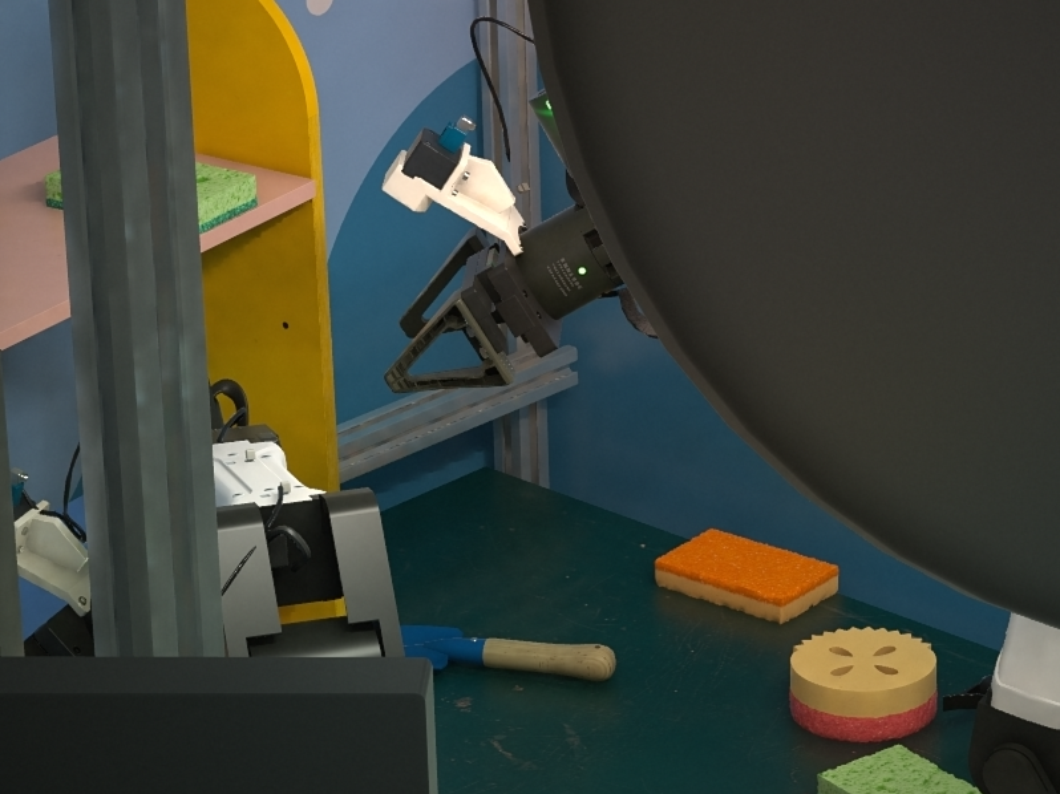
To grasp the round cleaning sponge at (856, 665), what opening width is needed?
About 0.3 feet.
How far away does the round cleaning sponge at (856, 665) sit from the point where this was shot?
About 11.2 feet.
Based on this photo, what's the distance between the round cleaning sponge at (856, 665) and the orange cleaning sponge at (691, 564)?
About 0.8 feet.
